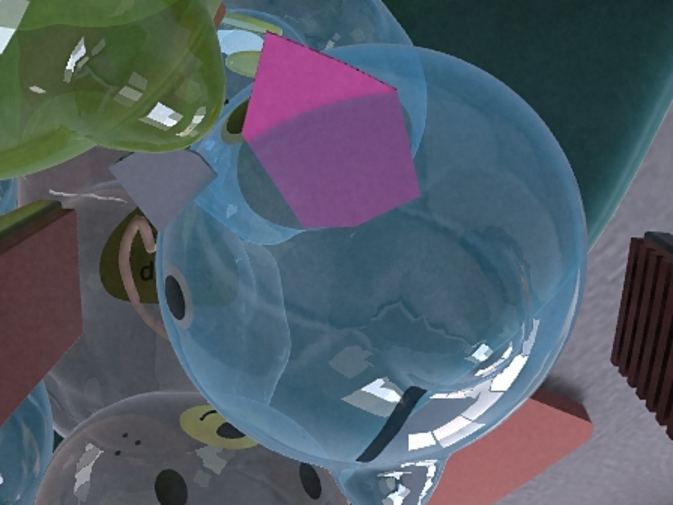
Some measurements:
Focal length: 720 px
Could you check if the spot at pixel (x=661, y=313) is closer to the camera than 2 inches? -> No.
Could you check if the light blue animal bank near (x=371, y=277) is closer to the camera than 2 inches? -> No.
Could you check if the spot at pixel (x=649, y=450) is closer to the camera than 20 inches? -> No.
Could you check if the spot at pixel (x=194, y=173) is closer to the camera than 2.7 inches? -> No.
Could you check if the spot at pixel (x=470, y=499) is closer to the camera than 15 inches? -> No.
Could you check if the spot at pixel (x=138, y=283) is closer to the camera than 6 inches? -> No.
